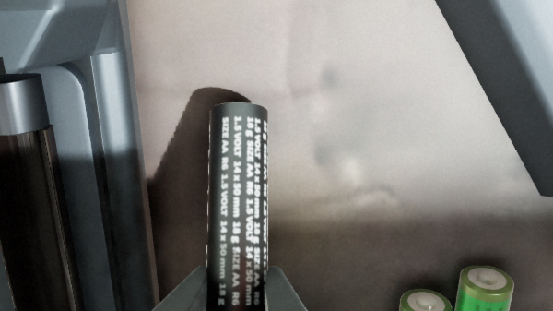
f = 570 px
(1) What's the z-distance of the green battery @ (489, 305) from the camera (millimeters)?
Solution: 155 mm
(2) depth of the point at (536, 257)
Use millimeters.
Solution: 164 mm
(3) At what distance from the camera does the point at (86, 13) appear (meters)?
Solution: 0.117 m
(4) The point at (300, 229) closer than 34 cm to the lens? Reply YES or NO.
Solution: YES
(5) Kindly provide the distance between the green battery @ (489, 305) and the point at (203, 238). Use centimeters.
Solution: 8.0 cm
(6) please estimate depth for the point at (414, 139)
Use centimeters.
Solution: 14.9 cm
